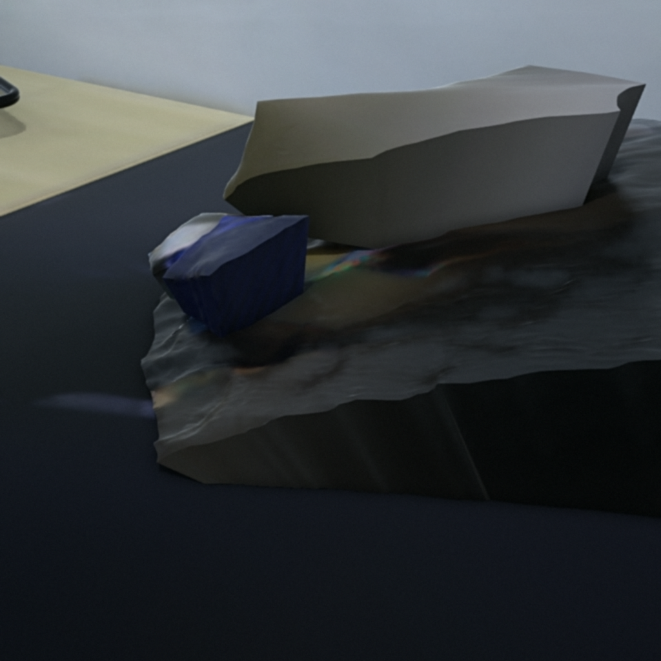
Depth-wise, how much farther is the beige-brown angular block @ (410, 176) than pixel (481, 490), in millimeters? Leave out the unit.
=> 83
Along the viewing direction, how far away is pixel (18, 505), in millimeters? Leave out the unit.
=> 491
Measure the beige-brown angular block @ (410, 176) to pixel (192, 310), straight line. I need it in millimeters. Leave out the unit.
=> 121
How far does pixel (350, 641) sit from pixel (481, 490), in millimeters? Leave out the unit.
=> 99
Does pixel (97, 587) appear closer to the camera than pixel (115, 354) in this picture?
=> yes
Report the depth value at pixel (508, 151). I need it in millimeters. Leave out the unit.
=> 566
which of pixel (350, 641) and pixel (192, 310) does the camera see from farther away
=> pixel (192, 310)
